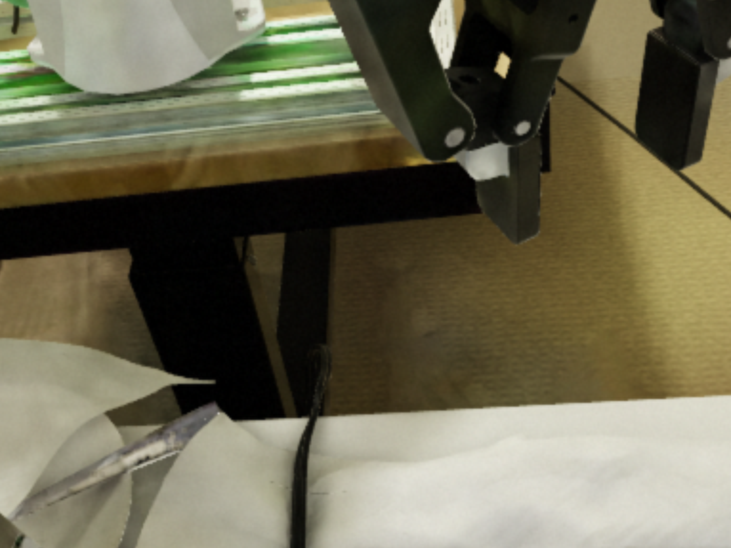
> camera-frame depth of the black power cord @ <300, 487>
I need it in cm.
47.4
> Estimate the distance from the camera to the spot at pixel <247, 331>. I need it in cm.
88.2
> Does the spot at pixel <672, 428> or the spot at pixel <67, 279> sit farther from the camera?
spot at pixel <67, 279>
